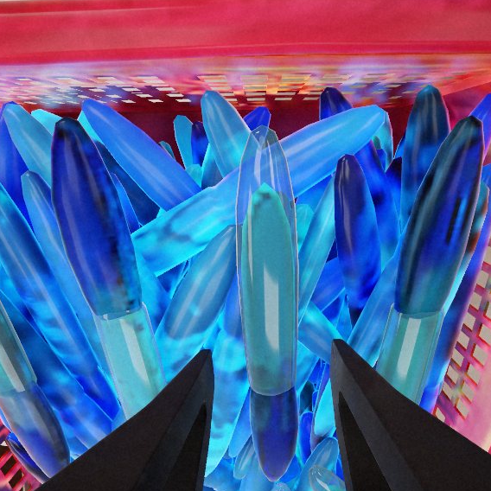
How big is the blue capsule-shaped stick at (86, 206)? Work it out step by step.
Physical span: about 4.8 cm
Endpoints: (61, 119), (118, 312)
Span in pixels = sqrt((118 - 61)^2 + (312 - 119)^2) = 201 px
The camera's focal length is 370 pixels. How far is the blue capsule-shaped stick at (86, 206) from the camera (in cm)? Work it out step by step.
Depth = focal length * physical span / span in pixels = 370 * 4.8 / 201 = 8.8 cm
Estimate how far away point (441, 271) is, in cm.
9.3
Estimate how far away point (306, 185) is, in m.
0.100
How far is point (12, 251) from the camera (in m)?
0.103
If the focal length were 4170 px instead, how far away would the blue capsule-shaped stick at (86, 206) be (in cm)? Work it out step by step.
Depth = focal length * physical span / span in pixels = 4170 * 4.8 / 201 = 99.6 cm
